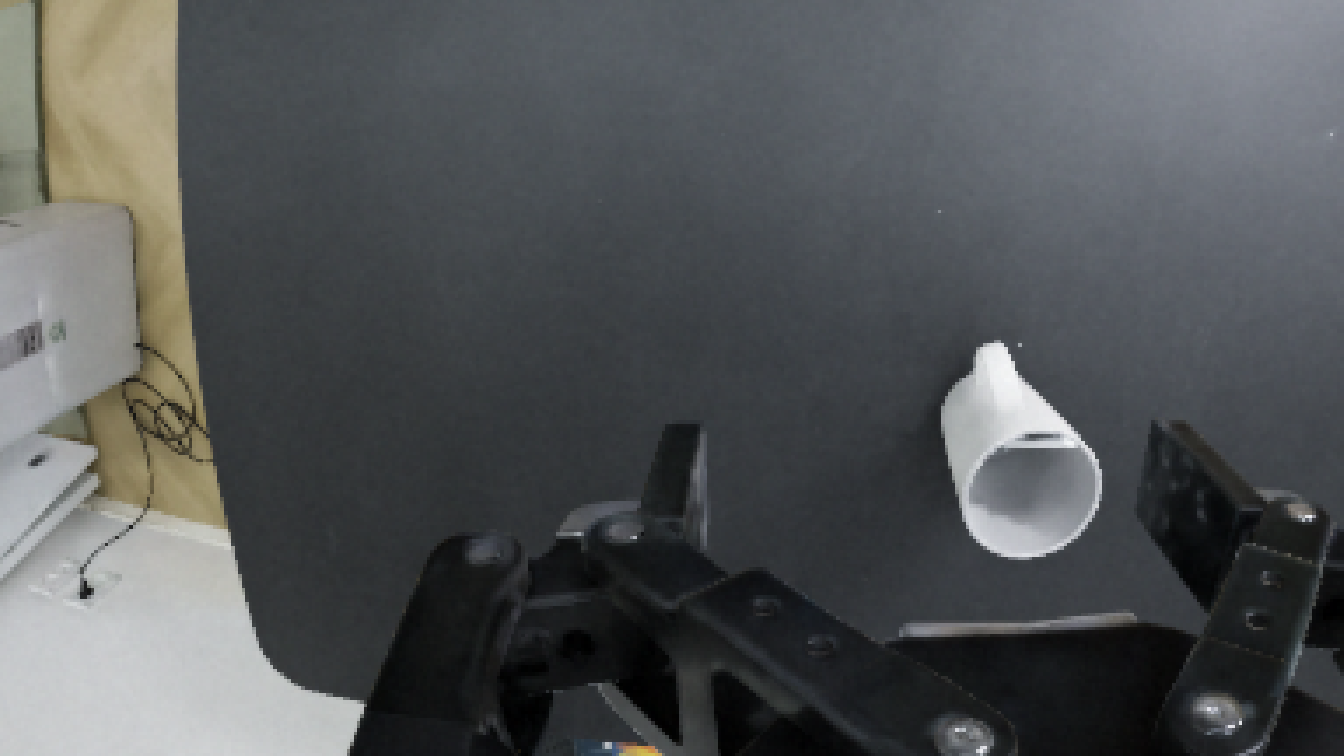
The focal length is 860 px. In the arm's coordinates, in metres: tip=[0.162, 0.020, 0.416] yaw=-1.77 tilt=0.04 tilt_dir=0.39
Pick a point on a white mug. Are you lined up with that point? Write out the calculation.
White mug: pixel (988, 477)
Spot straight below the gripper: (834, 186)
Error right in the image: about 0.109 m
Error up in the image: about -0.192 m
Image right, in the arm's axes = (cos(yaw), sin(yaw)) = (cos(-1.77), sin(-1.77)) = (-0.198, -0.980)
Image up, in the arm's axes = (-sin(yaw), cos(yaw)) = (0.980, -0.198)
Move = error right * image right + error up * image up = 0.109 * (-0.198, -0.980) + (-0.192) * (0.980, -0.198) = (-0.210, -0.069) m
Target = tip + move = (0.162, 0.020) + (-0.210, -0.069) = (-0.048, -0.049) m
Distance to move = sqrt((-0.210)^2 + (-0.069)^2) = 0.221 m
Lined up (within 0.02 m)? 0.221 >= 0.02, so no
